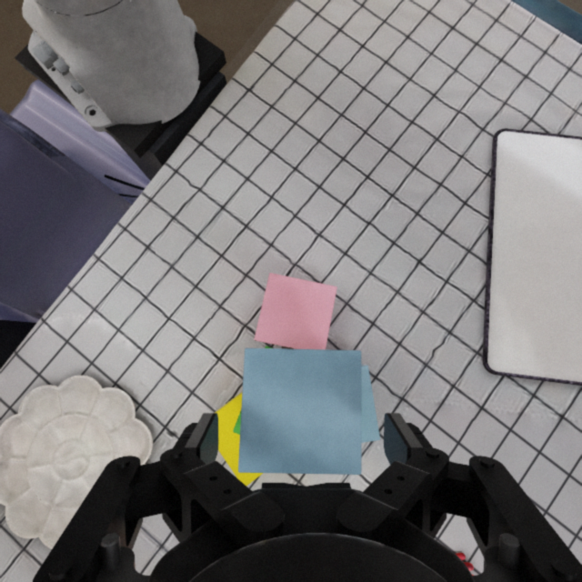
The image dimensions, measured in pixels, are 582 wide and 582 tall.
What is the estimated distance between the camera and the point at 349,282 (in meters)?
0.438

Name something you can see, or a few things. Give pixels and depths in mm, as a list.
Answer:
- blue cube (302, 417): 214 mm
- pink cube (285, 310): 364 mm

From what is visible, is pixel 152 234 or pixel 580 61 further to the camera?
pixel 580 61

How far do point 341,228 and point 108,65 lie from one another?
0.982 ft

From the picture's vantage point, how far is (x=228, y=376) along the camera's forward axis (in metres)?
0.423

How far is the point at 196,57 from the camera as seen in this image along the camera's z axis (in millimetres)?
461

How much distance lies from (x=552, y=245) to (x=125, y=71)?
0.516 m

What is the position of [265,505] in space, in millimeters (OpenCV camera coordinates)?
(-7, 61, 105)

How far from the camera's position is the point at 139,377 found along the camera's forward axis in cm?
42.3

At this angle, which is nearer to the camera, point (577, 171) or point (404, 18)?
point (577, 171)

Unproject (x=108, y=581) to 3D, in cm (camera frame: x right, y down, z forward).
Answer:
(-4.8, 7.7, 9.7)

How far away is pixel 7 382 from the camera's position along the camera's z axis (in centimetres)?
42.3

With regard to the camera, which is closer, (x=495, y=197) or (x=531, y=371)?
(x=531, y=371)

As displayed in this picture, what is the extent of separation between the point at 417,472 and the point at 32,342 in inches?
18.11

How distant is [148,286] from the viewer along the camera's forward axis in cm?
43.8

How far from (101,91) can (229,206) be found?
18.1 cm

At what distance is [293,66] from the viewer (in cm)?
48.0

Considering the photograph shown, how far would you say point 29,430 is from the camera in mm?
409
